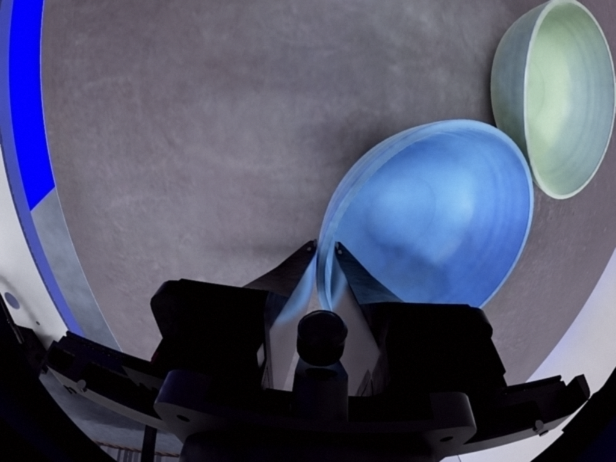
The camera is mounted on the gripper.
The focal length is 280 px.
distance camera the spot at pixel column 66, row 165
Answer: 0.130 metres
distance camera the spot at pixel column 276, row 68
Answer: 0.131 metres
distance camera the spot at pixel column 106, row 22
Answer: 0.097 metres
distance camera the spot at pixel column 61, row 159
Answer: 0.127 metres
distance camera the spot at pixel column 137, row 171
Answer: 0.144 metres
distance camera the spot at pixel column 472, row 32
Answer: 0.130 metres
